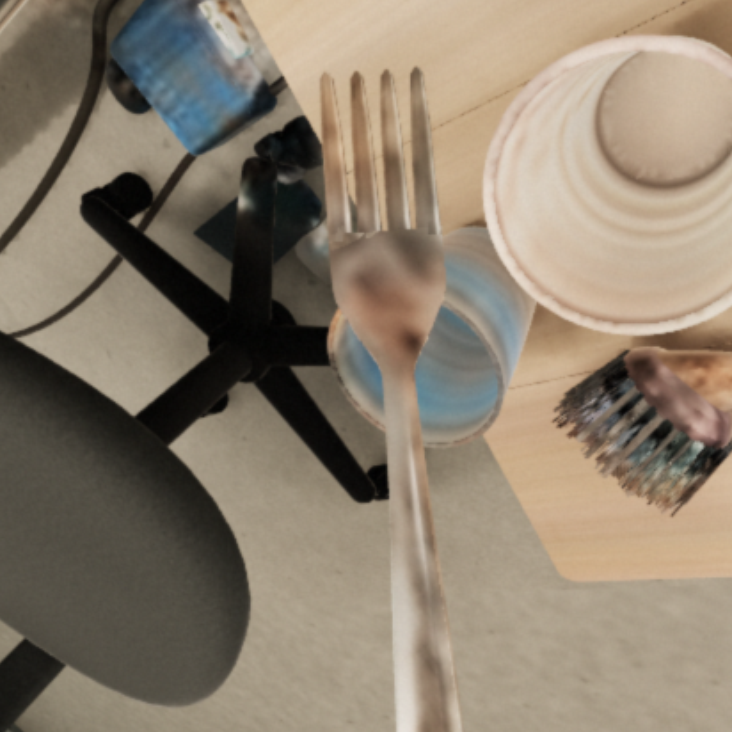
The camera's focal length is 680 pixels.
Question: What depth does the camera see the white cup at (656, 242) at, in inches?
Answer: 9.7 in.

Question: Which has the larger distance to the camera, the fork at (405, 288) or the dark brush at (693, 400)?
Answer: The dark brush.

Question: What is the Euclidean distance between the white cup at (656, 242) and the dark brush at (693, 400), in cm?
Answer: 7.8 cm.

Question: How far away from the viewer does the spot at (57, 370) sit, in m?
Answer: 0.559 m.

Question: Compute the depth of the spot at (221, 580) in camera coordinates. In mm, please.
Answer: 572 mm.

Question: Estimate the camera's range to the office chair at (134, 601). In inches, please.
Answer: 24.7 in.

